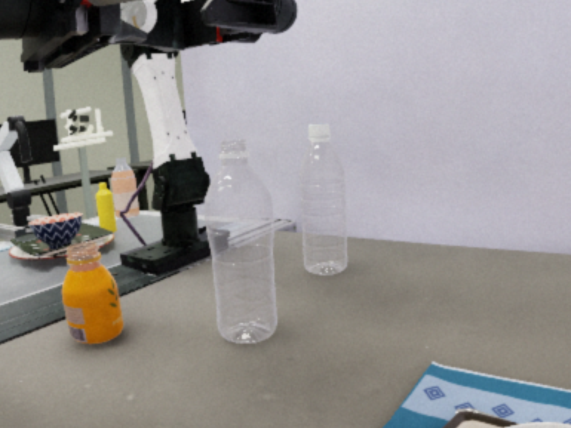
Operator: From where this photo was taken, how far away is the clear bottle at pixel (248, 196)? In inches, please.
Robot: 16 in.
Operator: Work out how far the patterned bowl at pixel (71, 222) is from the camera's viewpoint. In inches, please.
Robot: 29 in.
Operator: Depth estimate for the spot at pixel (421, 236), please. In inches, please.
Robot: 33 in.
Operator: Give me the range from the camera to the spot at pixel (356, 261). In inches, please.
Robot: 27 in.
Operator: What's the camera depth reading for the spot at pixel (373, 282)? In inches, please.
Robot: 24 in.
